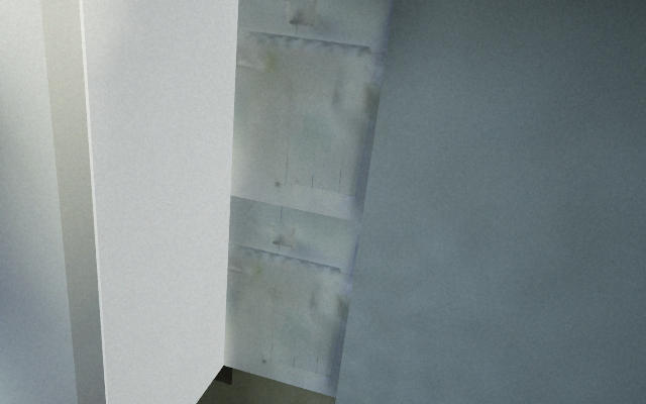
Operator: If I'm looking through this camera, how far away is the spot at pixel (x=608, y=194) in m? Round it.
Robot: 1.6 m
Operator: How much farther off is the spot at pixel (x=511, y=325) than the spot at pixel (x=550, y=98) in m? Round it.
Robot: 0.3 m
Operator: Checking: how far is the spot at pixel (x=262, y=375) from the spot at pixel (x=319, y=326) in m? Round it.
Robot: 0.4 m
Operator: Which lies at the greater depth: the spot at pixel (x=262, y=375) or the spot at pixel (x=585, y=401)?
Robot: The spot at pixel (x=262, y=375)
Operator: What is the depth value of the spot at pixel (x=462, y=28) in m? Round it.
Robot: 1.5 m
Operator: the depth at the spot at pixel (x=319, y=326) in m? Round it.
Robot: 2.0 m
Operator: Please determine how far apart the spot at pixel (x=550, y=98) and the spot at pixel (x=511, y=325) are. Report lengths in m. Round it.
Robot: 0.8 m
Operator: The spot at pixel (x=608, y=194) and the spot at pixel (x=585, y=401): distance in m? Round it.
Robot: 0.8 m
